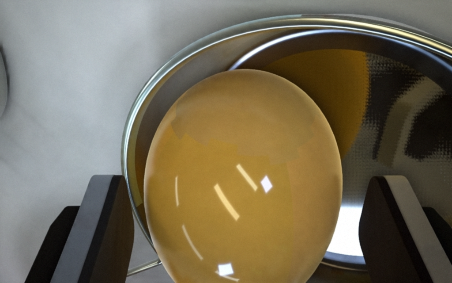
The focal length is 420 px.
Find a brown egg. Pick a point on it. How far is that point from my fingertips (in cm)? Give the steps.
Where the fingertips would meet: at (245, 190), depth ~ 10.2 cm
Brown egg: at (213, 221), depth ~ 7.6 cm
Forward = object depth - fingertip depth = 7.6 - 10.2 = -2.6 cm
Right of the fingertips ~ -0.7 cm
Down from the fingertips ~ 0.3 cm
Distance = sqrt(forward**2 + right**2 + down**2) = sqrt((-2.6)**2 + (-0.7)**2 + 0.3**2) = 2.7 cm
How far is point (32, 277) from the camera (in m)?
0.075
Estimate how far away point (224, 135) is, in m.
0.074
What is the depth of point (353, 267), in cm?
13.2
